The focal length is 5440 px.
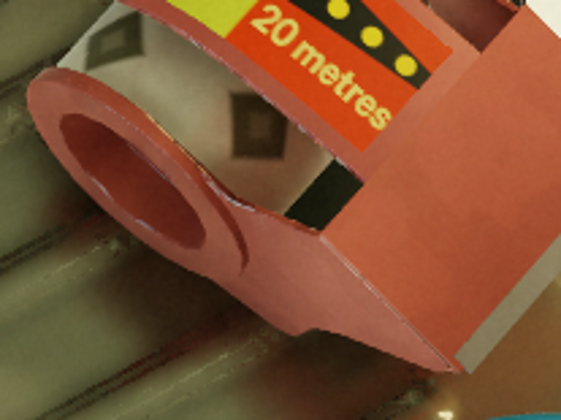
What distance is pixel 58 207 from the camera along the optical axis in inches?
36.71

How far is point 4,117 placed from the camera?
938mm

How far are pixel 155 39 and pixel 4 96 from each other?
2.12 inches

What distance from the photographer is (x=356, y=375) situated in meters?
0.920

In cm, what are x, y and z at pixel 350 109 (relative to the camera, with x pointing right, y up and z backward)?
(1.1, 1.6, -87.5)

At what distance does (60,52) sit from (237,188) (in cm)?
6.4

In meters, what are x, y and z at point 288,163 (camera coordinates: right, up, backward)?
(0.001, 0.008, -0.899)

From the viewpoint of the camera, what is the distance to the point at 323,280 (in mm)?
885

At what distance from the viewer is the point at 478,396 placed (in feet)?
3.013

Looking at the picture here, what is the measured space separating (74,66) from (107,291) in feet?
0.154

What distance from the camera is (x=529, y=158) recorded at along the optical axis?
2.895ft

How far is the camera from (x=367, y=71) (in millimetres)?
877

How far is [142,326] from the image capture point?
0.924m
